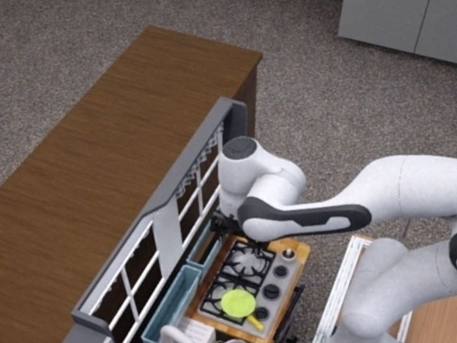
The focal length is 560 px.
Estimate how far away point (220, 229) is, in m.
1.34
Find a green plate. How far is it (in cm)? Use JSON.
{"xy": [242, 299], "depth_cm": 161.0}
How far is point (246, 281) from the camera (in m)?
1.66
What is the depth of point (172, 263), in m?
1.43
